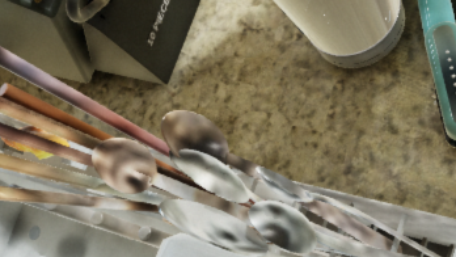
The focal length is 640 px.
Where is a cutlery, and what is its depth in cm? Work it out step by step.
Location: (215, 230)
Edges: (163, 202), (267, 253)
Size in pixels = √((267 − 163)² + (253 − 202)²) = 116 px
Actual size ≈ 5.2 cm
Distance from the camera = focal length × actual size ÷ size in pixels = 640 × 5.2 ÷ 116 = 28.7 cm
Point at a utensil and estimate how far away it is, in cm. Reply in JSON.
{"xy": [55, 175], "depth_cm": 29.4}
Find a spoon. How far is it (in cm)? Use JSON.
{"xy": [180, 129], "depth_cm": 30.1}
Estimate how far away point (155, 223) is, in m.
0.466
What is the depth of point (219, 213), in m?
0.305
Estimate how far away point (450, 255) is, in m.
0.389
